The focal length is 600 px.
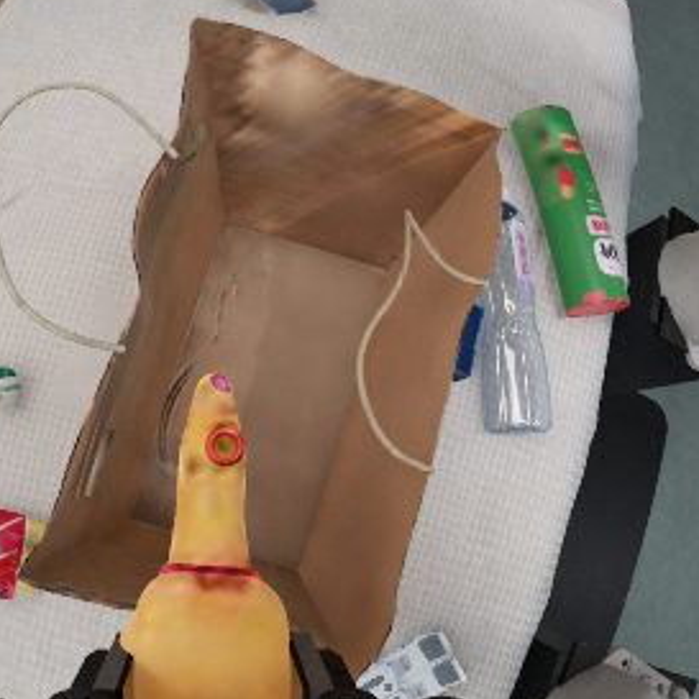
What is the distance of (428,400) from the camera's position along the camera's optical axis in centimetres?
27.1

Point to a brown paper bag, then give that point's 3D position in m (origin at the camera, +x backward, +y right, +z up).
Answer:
(257, 295), at (-0.512, -0.078, 0.047)

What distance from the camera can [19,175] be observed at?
0.493 metres

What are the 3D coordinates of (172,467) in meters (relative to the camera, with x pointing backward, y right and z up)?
(-0.466, -0.145, -0.095)

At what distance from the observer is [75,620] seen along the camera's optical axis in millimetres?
421

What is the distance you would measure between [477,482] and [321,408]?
15.6cm

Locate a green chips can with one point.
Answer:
[559,144]

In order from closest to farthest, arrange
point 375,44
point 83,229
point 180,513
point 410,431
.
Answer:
1. point 180,513
2. point 410,431
3. point 83,229
4. point 375,44

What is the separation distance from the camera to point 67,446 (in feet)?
1.481

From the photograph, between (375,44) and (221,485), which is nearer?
(221,485)

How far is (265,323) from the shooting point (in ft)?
1.666

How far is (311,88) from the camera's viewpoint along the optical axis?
0.996ft

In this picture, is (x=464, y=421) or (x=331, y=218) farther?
(x=464, y=421)

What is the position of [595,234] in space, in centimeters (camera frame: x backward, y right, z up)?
(-52.8, 22.9, 11.8)

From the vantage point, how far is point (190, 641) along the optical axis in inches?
4.53

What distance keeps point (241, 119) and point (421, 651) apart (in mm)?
443

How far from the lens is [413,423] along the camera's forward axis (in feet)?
0.934

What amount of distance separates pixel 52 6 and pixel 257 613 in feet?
2.246

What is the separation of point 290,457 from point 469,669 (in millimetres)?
259
